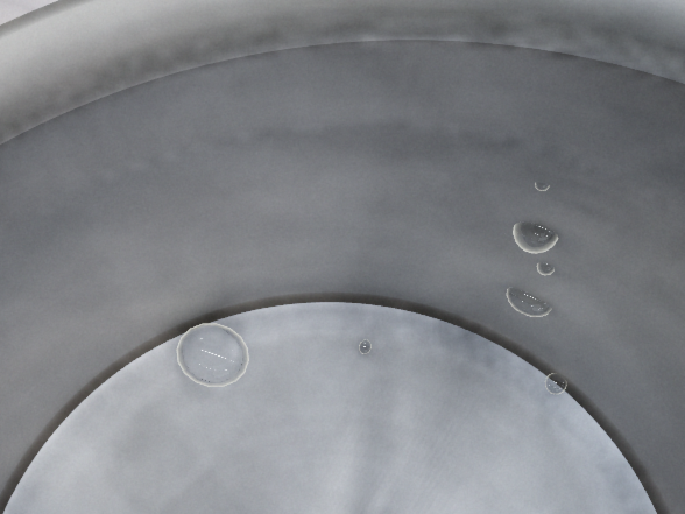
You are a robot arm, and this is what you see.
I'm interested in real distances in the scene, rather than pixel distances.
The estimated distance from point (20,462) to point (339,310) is 2.9 cm.
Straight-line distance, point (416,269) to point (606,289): 1.8 cm.
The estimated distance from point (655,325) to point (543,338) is 2.0 cm.
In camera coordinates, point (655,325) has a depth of 9.9 cm.
